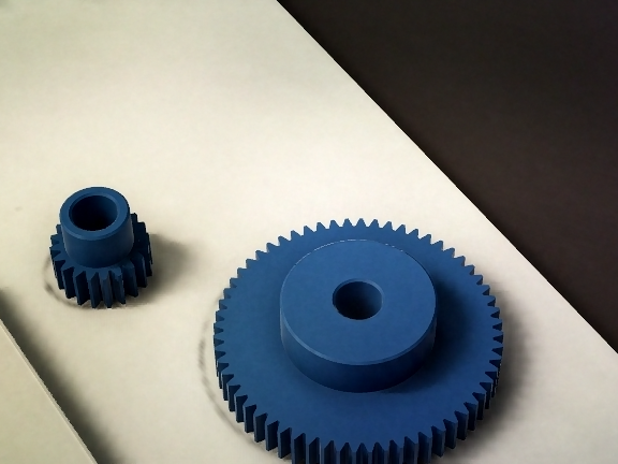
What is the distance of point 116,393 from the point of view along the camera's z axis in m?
0.357

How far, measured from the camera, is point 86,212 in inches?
14.57

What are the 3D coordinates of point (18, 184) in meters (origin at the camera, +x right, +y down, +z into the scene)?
(-0.070, -0.012, 0.397)

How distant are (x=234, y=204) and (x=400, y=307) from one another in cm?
6.3

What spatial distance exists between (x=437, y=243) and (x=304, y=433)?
0.059 m

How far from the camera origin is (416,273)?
0.352 metres

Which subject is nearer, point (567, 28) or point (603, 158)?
point (603, 158)

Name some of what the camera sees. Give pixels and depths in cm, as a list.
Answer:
- large blue gear (425, 332): 34.2 cm
- small blue gear (109, 248): 36.2 cm

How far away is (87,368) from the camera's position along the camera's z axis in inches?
14.23

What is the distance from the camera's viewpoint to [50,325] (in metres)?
0.369

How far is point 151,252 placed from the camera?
1.255 ft

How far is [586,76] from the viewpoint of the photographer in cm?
42.7

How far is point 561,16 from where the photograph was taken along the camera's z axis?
1.449ft

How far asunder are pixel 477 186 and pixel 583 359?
60mm

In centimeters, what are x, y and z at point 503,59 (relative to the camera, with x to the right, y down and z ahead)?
(5.1, -4.5, 43.1)

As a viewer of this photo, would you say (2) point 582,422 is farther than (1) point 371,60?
No

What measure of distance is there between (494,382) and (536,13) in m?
0.131

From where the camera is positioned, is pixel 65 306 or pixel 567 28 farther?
pixel 567 28
